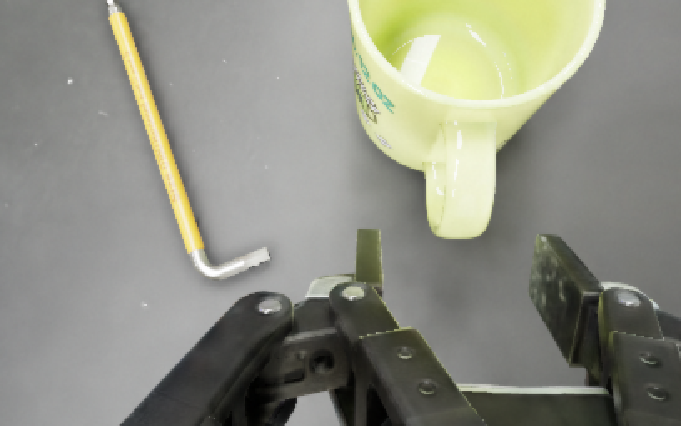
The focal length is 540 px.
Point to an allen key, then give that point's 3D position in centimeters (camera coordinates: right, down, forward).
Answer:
(179, 197), at (-7.5, -0.8, 25.6)

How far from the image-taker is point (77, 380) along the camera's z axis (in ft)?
0.831

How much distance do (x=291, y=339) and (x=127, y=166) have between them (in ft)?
0.608

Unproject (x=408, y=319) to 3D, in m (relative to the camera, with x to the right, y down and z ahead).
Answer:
(0.032, 0.049, 0.250)

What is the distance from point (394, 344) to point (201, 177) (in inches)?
7.45

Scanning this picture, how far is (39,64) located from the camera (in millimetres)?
279

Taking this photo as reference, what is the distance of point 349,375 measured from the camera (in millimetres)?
124

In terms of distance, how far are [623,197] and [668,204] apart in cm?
2.2

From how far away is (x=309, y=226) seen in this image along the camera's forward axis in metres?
0.259

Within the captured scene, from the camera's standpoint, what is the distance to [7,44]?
0.923 feet

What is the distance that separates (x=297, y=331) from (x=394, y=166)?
0.508 ft

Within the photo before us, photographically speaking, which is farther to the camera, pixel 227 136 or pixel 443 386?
pixel 227 136

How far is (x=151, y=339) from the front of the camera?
255 mm

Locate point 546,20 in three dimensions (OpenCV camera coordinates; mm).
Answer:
(85, -79, 213)

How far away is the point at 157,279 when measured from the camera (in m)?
0.259

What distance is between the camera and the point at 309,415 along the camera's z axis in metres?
0.246

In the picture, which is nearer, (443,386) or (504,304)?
(443,386)
